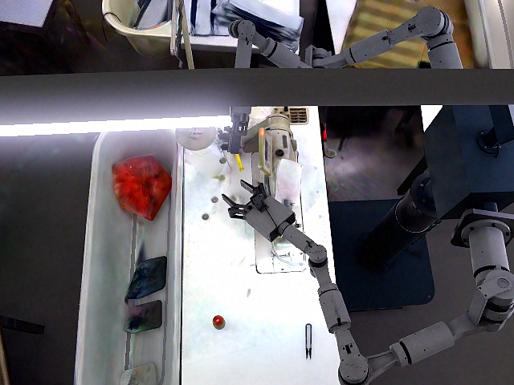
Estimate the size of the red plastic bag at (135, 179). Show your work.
Real size ≈ 23.3 cm
Opposite edges: (114, 167), (166, 197)
Size in pixels = sqrt((166 - 114)^2 + (197 - 167)^2) = 60 px
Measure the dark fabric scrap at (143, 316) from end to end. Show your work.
Real size ≈ 14.1 cm
Opposite edges: (124, 321), (162, 313)
Size in pixels = sqrt((162 - 124)^2 + (321 - 313)^2) = 39 px
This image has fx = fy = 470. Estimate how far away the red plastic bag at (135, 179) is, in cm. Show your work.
Distance = focal length * real size / size in pixels = 470 * 23.3 / 60 = 182.5 cm
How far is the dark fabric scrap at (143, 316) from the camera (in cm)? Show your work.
Distance = focal length * real size / size in pixels = 470 * 14.1 / 39 = 169.9 cm
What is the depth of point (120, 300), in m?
1.796
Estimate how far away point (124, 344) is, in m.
1.784
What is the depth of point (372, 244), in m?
2.040
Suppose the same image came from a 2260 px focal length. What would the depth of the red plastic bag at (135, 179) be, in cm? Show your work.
Distance = focal length * real size / size in pixels = 2260 * 23.3 / 60 = 877.6 cm
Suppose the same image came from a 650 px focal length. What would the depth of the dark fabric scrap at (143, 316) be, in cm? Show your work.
Distance = focal length * real size / size in pixels = 650 * 14.1 / 39 = 235.0 cm
